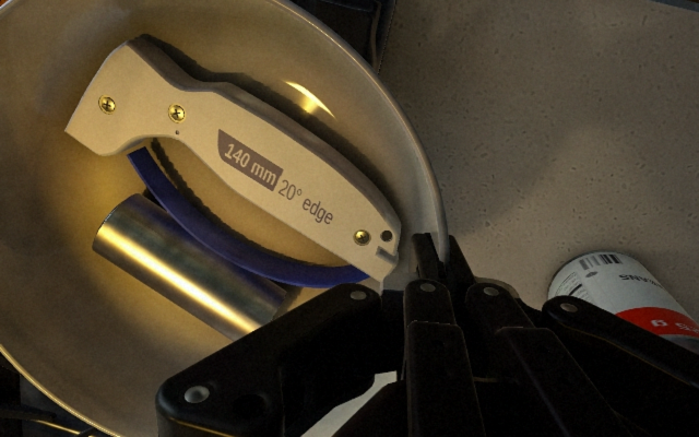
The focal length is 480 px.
Q1. how to center the jaws on the silver metal cylinder at column 187, row 260? left or right, up or down, how much
Roughly is fine.
A1. 10 centimetres to the left, 1 centimetre down

Q2. Before grasping, in my camera's picture, do I need to go up or down to point straight at the knife sharpener at column 345, row 196?
A2. up

Q3. How deep is the knife sharpener at column 345, row 196 relative to the fingertips, in the gripper's pointing direction? Roughly is fine.
A3. 2 centimetres

